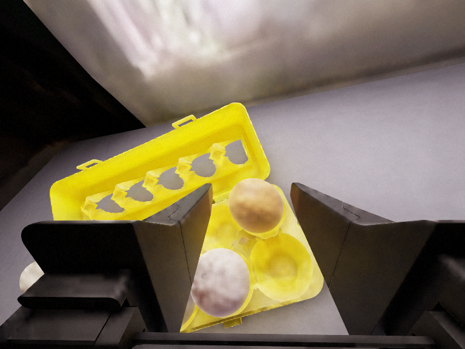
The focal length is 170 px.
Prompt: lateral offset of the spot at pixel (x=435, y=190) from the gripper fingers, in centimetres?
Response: 15.5 centimetres to the right

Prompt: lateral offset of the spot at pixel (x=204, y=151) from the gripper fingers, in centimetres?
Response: 5.1 centimetres to the left

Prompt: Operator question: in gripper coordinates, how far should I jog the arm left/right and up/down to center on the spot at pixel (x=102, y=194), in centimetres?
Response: 18.6 centimetres to the left; 6.0 centimetres down

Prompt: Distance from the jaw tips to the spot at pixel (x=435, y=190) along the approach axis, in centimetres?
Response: 2.6 centimetres

